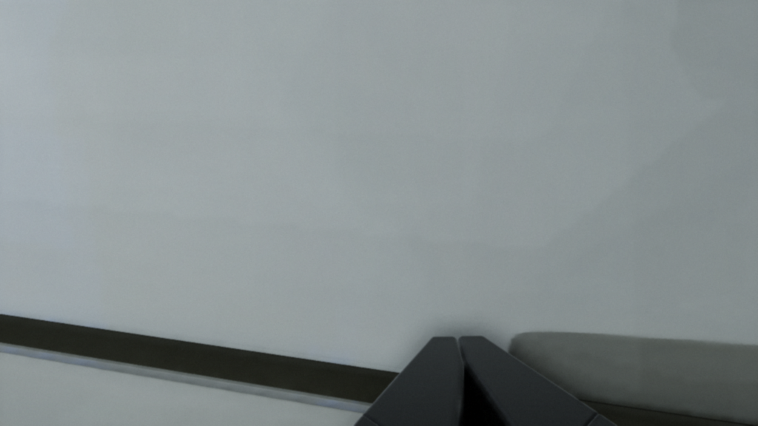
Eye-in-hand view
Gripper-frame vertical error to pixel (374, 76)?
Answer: 4.7 cm up
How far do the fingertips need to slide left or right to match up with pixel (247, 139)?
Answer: 3.6 cm to the left
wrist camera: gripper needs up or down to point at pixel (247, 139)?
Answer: up
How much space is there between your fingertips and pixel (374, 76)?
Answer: 5.0 cm
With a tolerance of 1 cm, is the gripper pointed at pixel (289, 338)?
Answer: no
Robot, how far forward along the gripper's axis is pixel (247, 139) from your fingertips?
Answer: 1.5 cm
